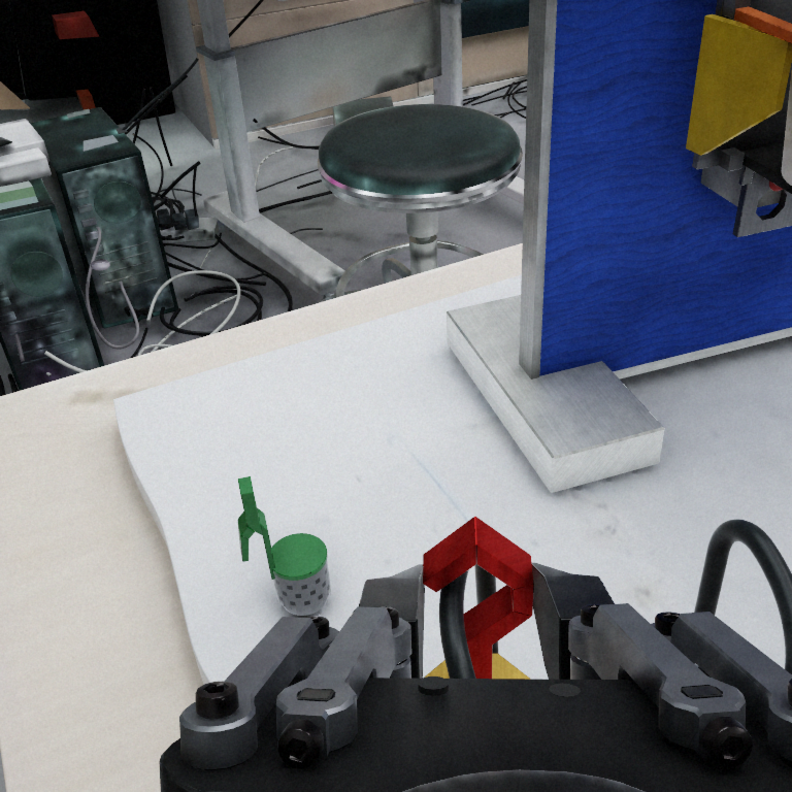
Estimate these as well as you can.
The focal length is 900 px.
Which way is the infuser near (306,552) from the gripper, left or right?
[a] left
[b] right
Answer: [a] left
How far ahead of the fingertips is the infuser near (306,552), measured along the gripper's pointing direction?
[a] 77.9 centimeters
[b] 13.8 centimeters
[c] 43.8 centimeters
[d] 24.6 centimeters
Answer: [b] 13.8 centimeters
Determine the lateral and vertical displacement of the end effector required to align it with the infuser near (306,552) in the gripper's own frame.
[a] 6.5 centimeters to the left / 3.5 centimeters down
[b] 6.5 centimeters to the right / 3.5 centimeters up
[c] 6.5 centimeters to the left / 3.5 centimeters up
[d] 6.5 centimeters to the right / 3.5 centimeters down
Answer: [a] 6.5 centimeters to the left / 3.5 centimeters down
